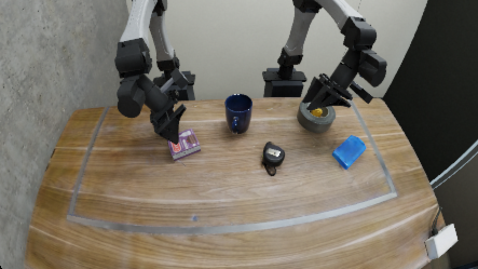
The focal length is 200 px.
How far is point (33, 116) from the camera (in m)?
0.42
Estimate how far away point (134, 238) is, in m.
0.39
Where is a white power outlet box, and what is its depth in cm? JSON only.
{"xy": [433, 246], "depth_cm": 32.5}
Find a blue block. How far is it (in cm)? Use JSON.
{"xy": [349, 158], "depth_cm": 56.0}
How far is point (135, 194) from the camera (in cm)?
46.9
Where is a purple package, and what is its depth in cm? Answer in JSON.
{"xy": [190, 138], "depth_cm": 57.0}
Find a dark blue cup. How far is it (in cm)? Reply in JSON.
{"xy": [240, 123], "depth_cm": 58.4}
